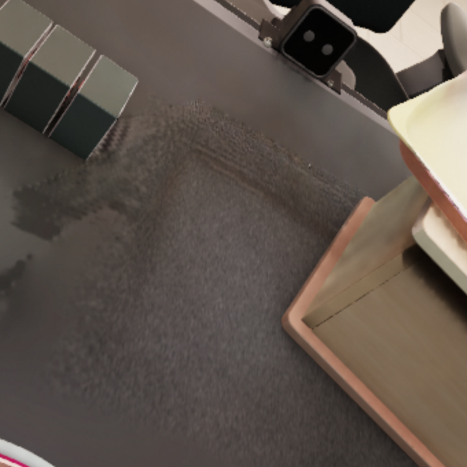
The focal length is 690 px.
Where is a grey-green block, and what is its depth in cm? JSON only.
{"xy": [24, 102], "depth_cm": 34.0}
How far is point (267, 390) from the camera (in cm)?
34.9
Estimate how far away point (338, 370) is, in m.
0.375
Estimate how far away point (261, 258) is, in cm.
39.9
